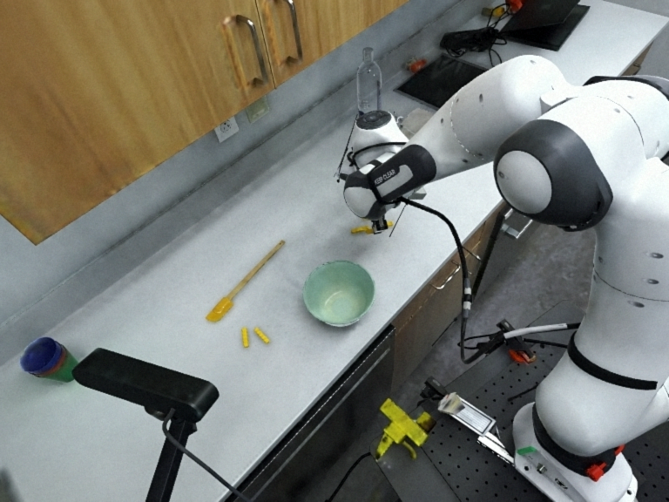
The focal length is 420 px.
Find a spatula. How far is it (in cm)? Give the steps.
Position in the image: (223, 307)
Edges: (210, 321), (282, 239)
Apparent size = sqrt((282 - 210)^2 + (321 - 239)^2) = 109 px
Real size: about 28.8 cm
Distance from the camera = focal length * real size / apparent size = 420 * 28.8 / 109 = 111.0 cm
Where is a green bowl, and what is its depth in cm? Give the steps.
Position in the image: (333, 283)
Edges: (314, 317), (364, 267)
Apparent size = sqrt((364 - 314)^2 + (317 - 267)^2) = 71 px
Real size: about 16.7 cm
Distance from the camera = focal length * real size / apparent size = 420 * 16.7 / 71 = 98.8 cm
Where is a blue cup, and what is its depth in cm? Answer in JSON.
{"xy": [37, 351], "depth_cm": 94.5}
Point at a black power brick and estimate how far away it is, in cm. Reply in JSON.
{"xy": [479, 42], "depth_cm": 158.3}
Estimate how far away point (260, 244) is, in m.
1.169
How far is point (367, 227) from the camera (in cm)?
115.7
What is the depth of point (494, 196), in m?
1.193
